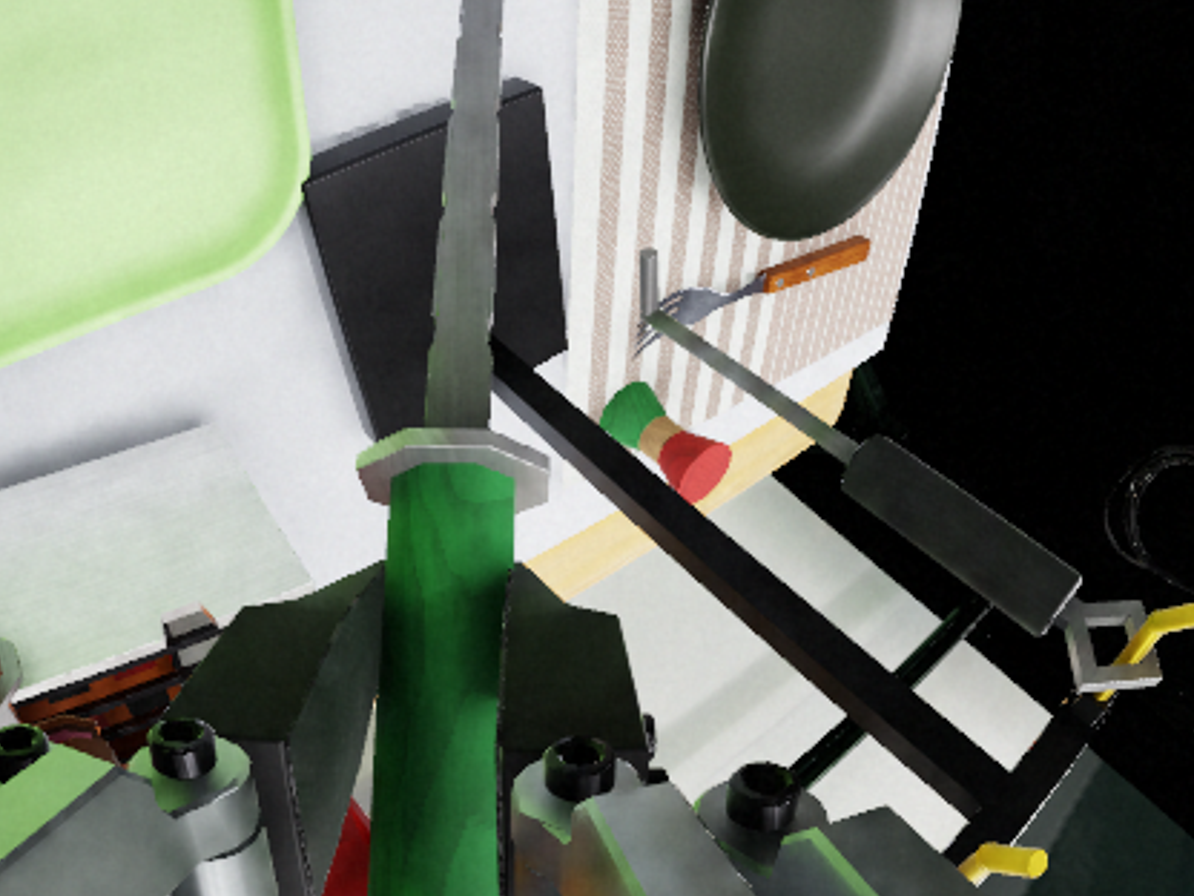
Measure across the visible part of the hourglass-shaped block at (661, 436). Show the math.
Real size: about 6.7 cm
Opposite edges: (611, 398), (719, 482)
Size in the image = sqrt((719 - 611)^2 + (482 - 398)^2) = 137 px
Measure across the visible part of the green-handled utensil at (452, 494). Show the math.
Real size: about 2.8 cm
Opposite edges: (364, 493), (547, 496)
Size in the image = sqrt((547 - 364)^2 + (496 - 493)^2) = 183 px
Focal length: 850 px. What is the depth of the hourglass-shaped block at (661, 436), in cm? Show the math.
Distance = focal length * real size / size in the image = 850 * 6.7 / 137 = 41.6 cm
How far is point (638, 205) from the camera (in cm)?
36.3
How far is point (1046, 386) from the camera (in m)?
1.37
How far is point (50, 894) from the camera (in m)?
0.04
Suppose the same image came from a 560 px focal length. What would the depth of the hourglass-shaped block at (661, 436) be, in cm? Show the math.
Distance = focal length * real size / size in the image = 560 * 6.7 / 137 = 27.4 cm
